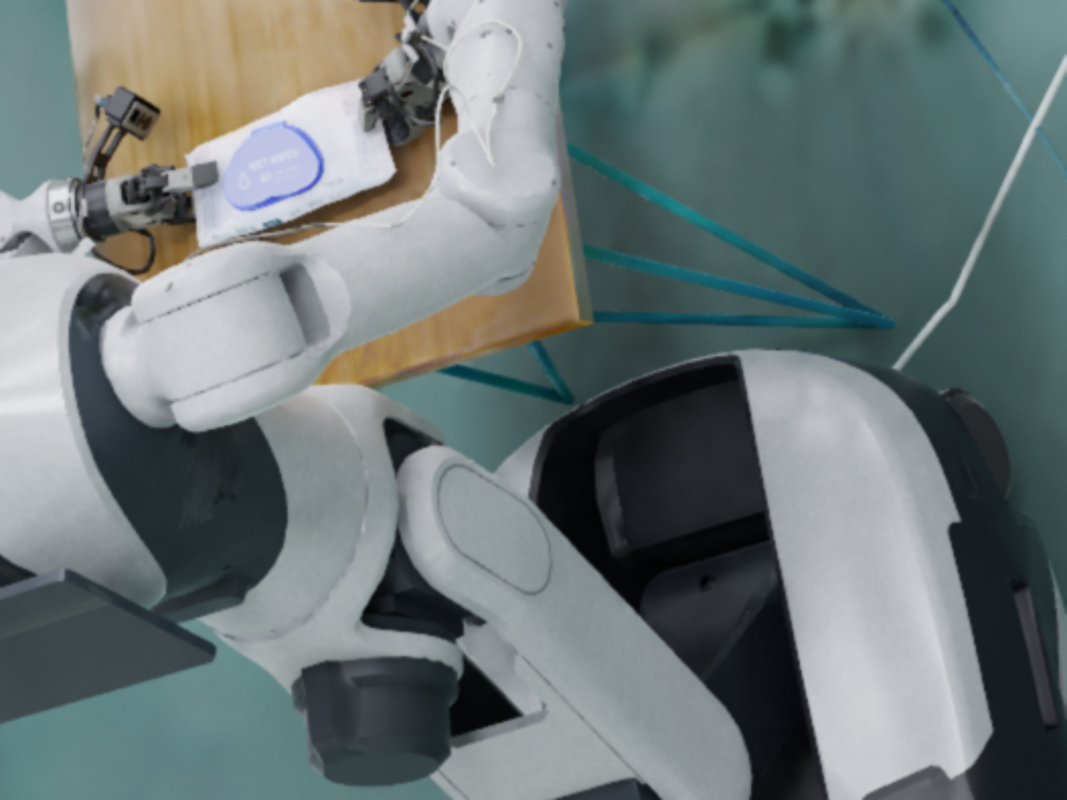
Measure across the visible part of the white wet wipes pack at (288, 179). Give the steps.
Real size ≈ 10.6 cm
Edges: (264, 117), (302, 214)
Size in the image = √((302 − 264)² + (214 − 117)²) = 104 px
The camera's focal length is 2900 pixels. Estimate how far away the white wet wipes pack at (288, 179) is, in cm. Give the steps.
Depth = focal length × real size / size in the image = 2900 × 10.6 / 104 = 295.6 cm
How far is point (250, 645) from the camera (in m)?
2.519
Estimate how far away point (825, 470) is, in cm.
285.1
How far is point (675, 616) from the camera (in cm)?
303.4
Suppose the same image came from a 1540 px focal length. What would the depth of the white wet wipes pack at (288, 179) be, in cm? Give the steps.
Depth = focal length × real size / size in the image = 1540 × 10.6 / 104 = 157.0 cm
